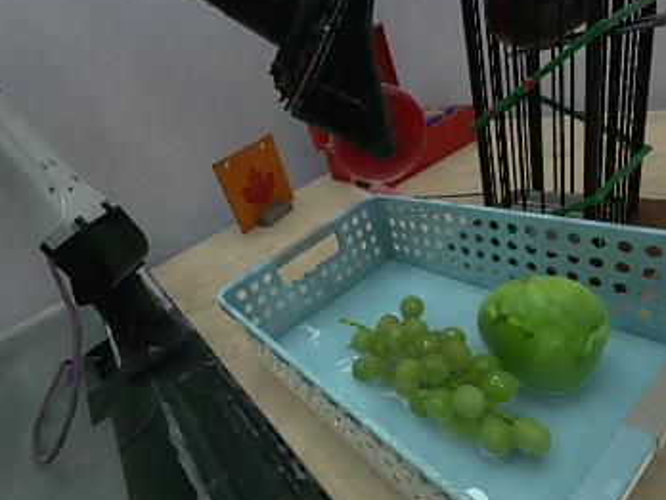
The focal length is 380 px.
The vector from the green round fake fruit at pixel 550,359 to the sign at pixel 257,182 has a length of 0.551 metres.
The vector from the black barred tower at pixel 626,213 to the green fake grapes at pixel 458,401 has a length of 0.278 metres.
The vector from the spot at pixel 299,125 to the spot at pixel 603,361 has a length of 0.743 metres.
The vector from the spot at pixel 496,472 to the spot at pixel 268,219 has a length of 0.526 metres.
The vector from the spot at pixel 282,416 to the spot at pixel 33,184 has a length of 0.324 metres.
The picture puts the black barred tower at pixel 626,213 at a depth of 0.381 metres.
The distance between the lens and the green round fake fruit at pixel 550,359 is 0.232 metres.
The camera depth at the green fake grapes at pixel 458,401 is 0.228 metres.
